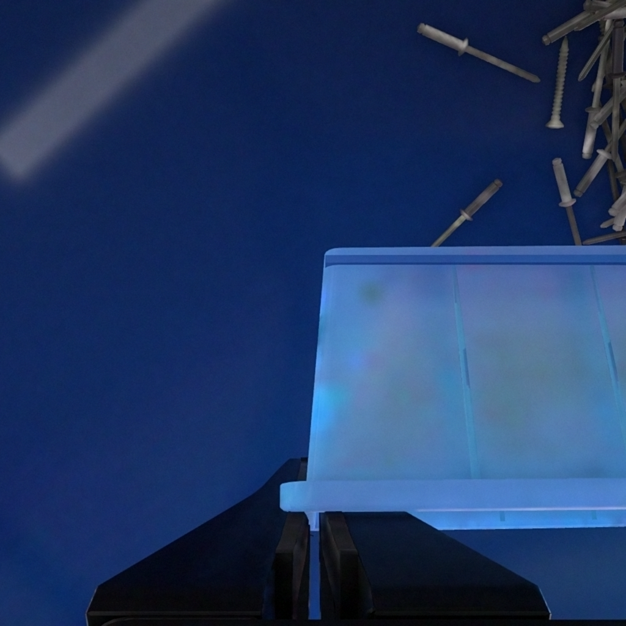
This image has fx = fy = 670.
Q: Depth reading at the surface at (622, 90) (inches)?
A: About 9.0 in.
Q: What's the distance to the surface at (421, 329) from the camera position (inches)?
A: Around 4.9 in.
Q: What distance separates the surface at (616, 11) from the camera (inches)?
A: Roughly 8.5 in.
Q: What's the depth to the surface at (593, 409) (inches)?
A: I'd estimate 4.6 in.
Q: Of the two, the surface at (410, 299) and the surface at (291, 520), which is closest to the camera?
A: The surface at (291, 520) is the nearer one.
Q: Estimate depth: the surface at (545, 428). [inches]
A: Looks like 4.6 in.
